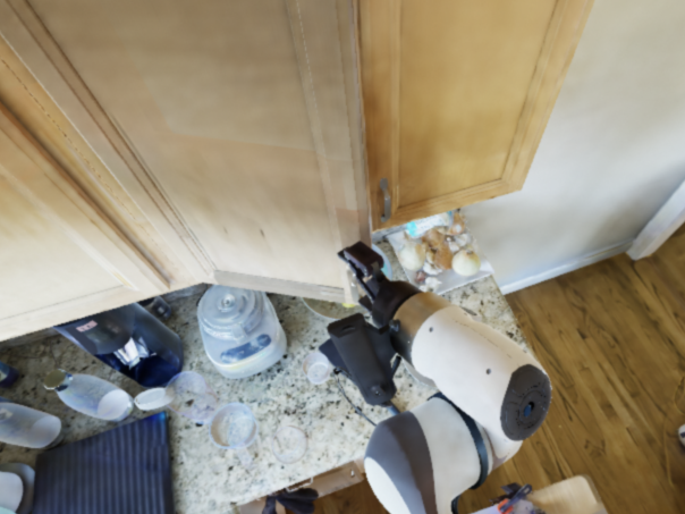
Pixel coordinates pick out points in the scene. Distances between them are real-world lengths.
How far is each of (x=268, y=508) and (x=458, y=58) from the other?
1255mm

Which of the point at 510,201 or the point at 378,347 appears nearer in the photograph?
the point at 378,347

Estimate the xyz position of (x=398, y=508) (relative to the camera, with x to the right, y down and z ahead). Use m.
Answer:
(0.057, 0.238, 0.405)

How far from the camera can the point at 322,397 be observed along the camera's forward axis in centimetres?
123.9

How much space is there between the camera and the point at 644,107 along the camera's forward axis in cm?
132.9

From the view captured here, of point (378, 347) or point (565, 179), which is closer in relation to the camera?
point (378, 347)

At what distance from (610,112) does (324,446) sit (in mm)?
1361

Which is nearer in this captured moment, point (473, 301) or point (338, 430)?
point (338, 430)

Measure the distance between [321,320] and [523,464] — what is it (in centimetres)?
126.6

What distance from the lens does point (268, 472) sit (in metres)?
1.156

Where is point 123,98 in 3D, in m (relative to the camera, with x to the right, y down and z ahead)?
(-0.231, -0.173, 0.505)

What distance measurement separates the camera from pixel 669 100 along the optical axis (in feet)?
4.377

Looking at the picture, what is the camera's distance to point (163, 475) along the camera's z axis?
117.1cm

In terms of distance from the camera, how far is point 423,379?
47.93 inches

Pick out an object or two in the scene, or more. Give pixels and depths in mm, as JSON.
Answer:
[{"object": "translucent bottle", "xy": [111, 404], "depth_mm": 1197}, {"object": "grey kitchen appliance", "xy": [239, 313], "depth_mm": 1222}, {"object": "clear measuring jug", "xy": [231, 419], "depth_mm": 1214}]

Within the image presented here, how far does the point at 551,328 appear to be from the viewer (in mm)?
2181

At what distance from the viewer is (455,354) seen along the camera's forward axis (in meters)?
0.410

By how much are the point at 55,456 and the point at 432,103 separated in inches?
50.40
